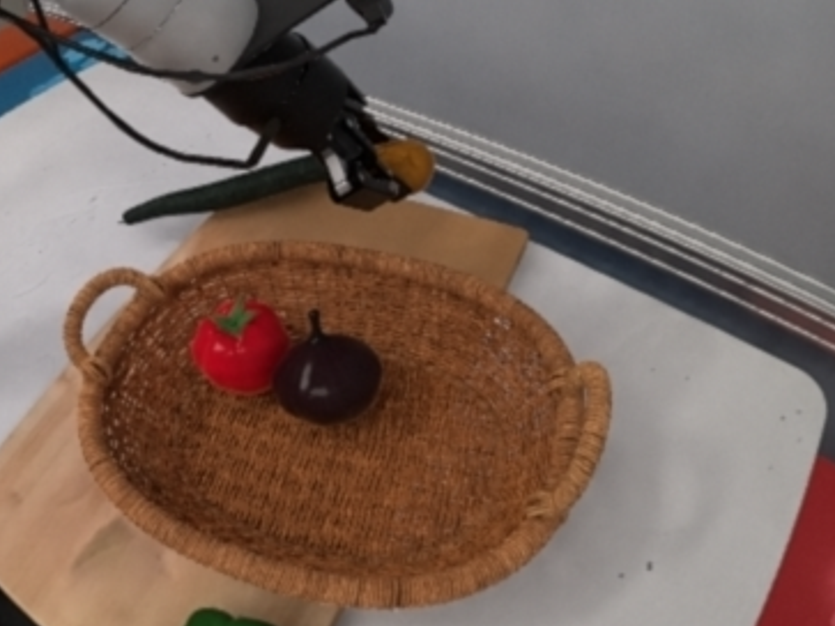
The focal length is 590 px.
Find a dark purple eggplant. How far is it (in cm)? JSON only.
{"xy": [309, 385], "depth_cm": 41.0}
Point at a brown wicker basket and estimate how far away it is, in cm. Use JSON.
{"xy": [479, 551], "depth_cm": 35.3}
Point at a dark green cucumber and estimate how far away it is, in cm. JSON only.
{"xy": [159, 208], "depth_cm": 64.0}
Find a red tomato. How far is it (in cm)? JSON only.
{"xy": [256, 337], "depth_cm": 44.3}
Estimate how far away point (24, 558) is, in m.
0.358
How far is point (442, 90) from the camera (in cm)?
89.2
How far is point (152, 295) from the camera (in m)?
0.455
